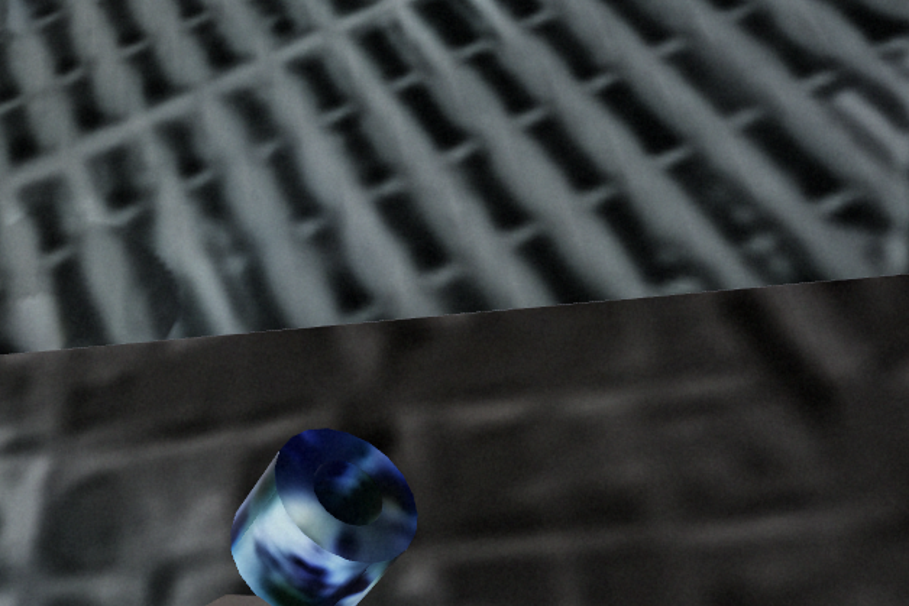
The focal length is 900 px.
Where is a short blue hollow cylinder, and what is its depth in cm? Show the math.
Position in the image: (291, 530)
Opposite edges: (257, 480), (387, 571)
Apparent span = √((387 - 257)² + (571 - 480)²) = 159 px
Actual span ≈ 1.7 cm
Distance = focal length × actual span / apparent span = 900 × 1.7 / 159 = 9.6 cm
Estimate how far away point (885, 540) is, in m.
0.103
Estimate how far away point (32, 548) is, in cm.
12.0
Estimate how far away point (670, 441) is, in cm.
11.3
